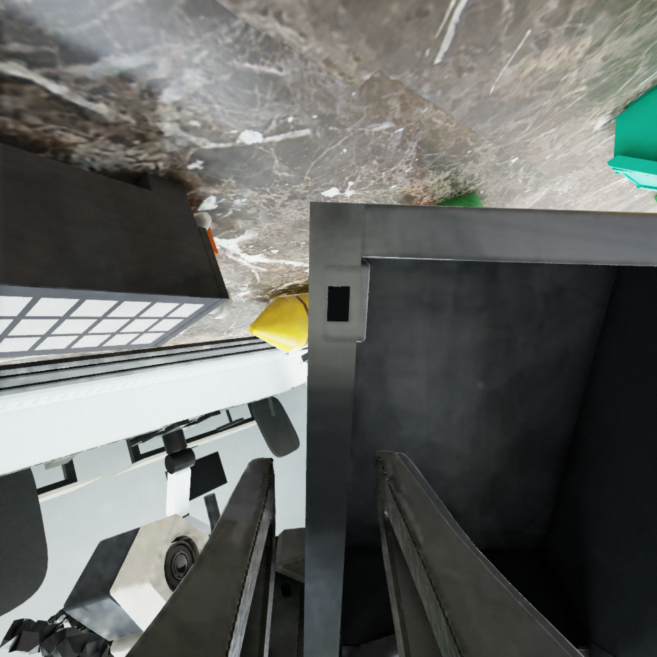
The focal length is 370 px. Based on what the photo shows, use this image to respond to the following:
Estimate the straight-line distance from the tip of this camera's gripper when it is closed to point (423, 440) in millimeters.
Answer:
73

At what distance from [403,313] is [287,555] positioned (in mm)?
146

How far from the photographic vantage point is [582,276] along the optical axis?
5.46 inches

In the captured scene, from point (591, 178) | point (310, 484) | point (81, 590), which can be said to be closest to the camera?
point (310, 484)

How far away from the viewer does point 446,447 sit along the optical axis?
0.16 m

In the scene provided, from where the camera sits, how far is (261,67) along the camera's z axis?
113mm

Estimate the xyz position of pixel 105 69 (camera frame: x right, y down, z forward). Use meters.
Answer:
(-0.058, -0.068, 0.097)

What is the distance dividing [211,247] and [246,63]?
0.205ft

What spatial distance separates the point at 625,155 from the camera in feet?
0.74

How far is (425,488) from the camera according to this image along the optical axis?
0.08 metres

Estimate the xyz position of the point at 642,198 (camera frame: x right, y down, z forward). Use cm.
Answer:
(40.5, -16.8, 48.0)

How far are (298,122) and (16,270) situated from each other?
0.10m

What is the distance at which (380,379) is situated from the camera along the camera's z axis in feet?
0.50

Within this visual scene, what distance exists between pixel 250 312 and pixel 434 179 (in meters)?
0.18

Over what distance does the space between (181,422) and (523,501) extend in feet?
2.79

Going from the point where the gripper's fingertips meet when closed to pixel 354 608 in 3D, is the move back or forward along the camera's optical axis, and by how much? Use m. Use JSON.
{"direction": "forward", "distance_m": 0.056}

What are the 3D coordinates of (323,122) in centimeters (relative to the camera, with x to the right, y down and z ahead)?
(-0.2, -8.0, 14.4)

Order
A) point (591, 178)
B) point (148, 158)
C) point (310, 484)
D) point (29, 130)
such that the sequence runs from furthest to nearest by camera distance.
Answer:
point (591, 178) > point (148, 158) > point (29, 130) > point (310, 484)

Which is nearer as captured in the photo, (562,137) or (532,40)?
(532,40)

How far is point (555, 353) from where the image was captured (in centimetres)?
14.8

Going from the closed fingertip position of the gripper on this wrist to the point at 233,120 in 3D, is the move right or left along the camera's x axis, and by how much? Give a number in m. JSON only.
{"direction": "left", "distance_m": 0.033}

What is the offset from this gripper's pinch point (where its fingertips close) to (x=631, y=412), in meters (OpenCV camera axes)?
(0.106, -0.008, 0.030)

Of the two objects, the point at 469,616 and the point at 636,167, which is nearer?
the point at 469,616

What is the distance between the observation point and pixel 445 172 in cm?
21.9

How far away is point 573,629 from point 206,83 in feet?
0.80

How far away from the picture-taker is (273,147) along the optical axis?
147 millimetres

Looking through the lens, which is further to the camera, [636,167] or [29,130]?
[636,167]
